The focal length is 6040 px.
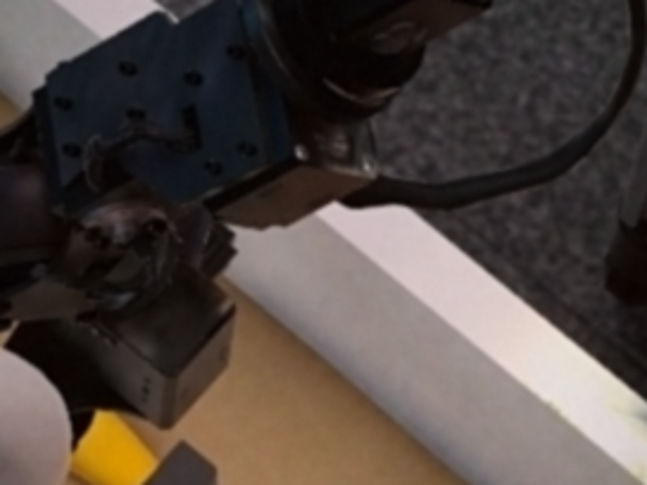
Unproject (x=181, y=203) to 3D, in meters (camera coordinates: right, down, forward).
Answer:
(-0.033, -0.009, 1.392)

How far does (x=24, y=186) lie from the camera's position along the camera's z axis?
57.61 inches

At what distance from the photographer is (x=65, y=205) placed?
4.677 ft

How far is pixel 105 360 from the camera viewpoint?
4.971 ft

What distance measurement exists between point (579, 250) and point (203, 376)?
2.059 feet

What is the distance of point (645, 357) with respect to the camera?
83.50 inches

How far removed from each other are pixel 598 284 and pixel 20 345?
0.622 m

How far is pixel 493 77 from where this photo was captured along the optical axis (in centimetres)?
215.5

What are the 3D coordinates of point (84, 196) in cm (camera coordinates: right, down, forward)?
(-5.6, -1.1, 142.1)

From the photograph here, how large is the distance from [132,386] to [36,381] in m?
0.177

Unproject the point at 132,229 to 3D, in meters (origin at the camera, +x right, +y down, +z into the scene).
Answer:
(-0.045, -0.003, 1.427)

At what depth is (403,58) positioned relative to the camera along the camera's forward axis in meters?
1.387

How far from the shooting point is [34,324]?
5.032ft

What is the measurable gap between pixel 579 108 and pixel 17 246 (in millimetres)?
716

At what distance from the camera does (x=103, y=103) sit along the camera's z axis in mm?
1416

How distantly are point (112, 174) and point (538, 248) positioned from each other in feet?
2.393

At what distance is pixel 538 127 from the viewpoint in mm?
2150
